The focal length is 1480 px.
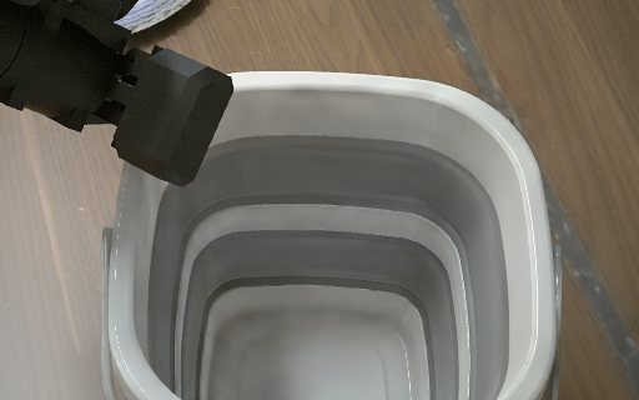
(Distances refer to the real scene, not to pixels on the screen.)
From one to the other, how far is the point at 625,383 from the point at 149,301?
0.380 meters

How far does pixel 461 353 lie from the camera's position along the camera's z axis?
89.2cm

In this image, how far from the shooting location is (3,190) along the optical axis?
110.2 centimetres

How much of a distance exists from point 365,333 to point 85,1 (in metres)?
0.342

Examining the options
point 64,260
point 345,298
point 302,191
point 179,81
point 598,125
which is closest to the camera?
point 179,81

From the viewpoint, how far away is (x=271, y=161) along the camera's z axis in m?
0.898

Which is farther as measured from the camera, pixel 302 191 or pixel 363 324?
pixel 363 324

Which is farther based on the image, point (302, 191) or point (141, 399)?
point (302, 191)

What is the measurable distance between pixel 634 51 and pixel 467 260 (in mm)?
391

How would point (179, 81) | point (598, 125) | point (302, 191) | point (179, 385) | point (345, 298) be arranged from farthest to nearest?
point (598, 125) > point (345, 298) > point (302, 191) > point (179, 385) > point (179, 81)

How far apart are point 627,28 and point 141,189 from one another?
566mm

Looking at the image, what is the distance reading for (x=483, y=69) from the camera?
3.929 feet

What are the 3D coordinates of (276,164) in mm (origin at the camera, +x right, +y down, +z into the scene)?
(-26, -22, 900)

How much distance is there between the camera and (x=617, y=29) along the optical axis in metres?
1.232

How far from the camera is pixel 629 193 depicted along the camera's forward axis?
3.708 ft

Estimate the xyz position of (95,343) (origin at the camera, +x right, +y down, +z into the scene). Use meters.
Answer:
(-0.156, 0.099, 1.029)

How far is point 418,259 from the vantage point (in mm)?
952

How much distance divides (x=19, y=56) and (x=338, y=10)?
1.744 feet

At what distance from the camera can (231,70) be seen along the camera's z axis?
118.4 cm

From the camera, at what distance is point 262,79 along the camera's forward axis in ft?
2.815

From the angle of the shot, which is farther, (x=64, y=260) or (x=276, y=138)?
(x=64, y=260)

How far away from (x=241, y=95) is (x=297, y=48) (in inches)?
13.82

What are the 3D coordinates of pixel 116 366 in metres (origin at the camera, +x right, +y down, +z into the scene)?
(-0.104, 0.085, 0.758)
